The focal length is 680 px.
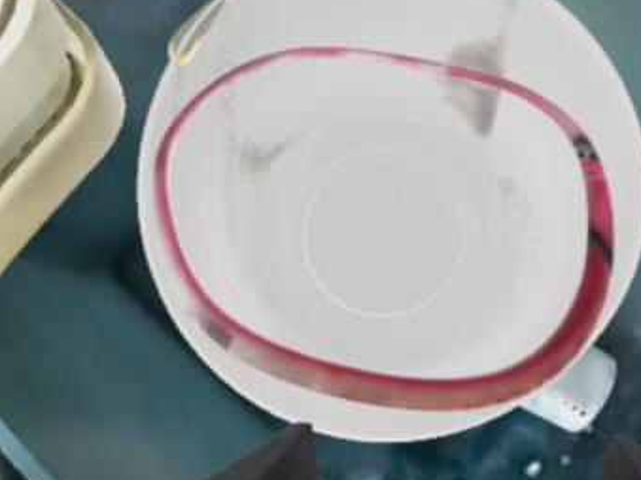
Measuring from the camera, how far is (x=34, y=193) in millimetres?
93

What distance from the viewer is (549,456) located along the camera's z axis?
23.0cm

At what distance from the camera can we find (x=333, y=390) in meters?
0.123

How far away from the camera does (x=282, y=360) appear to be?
0.410 ft

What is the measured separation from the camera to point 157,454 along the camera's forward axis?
169 millimetres
